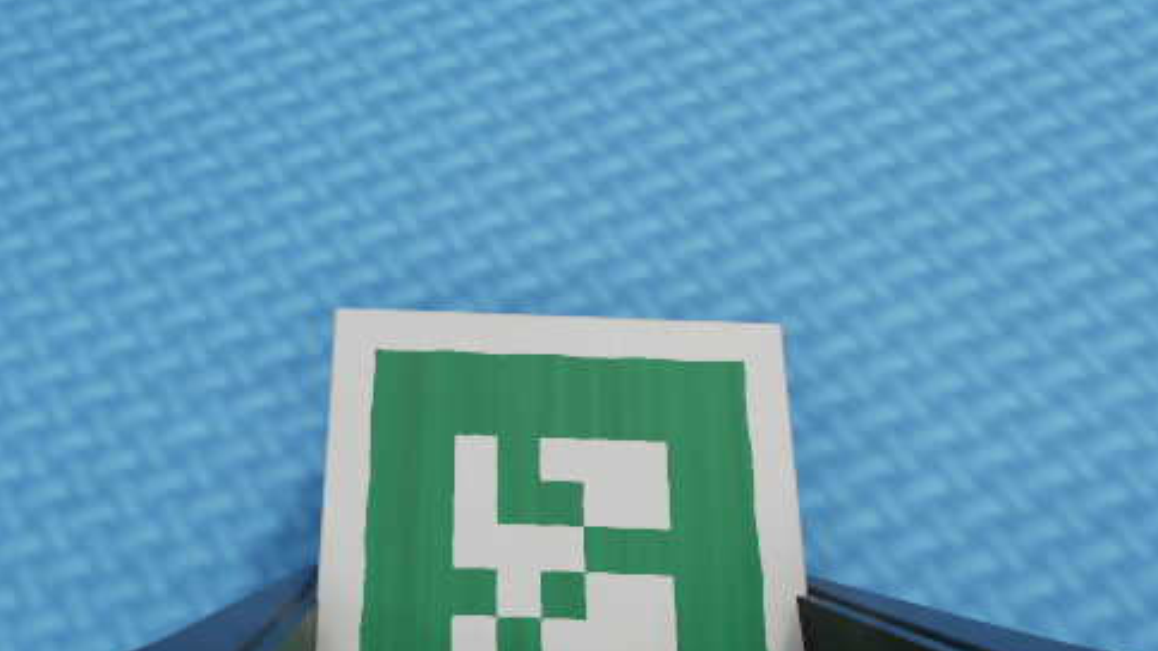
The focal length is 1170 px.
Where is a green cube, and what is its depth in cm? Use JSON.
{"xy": [553, 645], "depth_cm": 7.7}
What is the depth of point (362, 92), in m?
0.140
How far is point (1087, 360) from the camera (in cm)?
12.1
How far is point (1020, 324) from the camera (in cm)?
12.3
